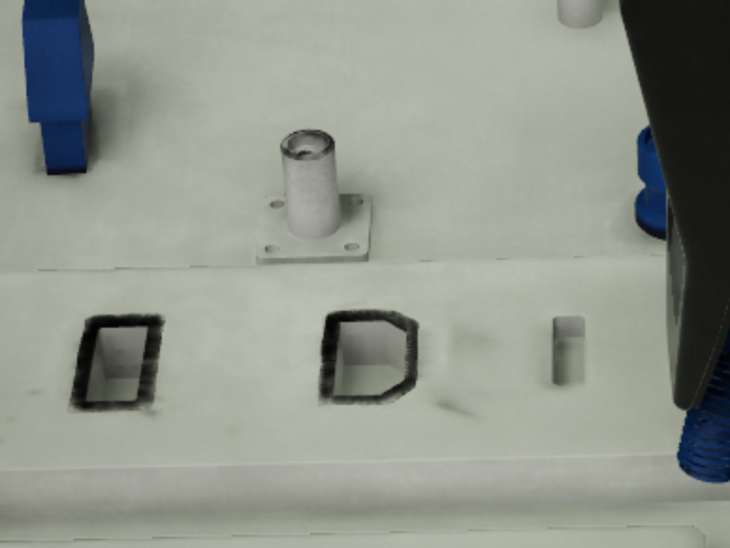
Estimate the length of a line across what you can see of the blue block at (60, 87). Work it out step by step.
Real size ≈ 1.1 cm
Opposite edges: (26, 87), (92, 87)
Apparent size = 92 - 26 = 66 px
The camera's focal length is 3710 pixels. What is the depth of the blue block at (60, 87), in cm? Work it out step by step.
Depth = focal length * real size / apparent size = 3710 * 1.1 / 66 = 61.8 cm
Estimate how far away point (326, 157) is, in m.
0.570
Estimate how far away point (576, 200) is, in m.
0.588
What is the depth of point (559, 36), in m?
0.628
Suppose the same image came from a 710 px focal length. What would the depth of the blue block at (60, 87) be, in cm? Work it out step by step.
Depth = focal length * real size / apparent size = 710 * 1.1 / 66 = 11.8 cm
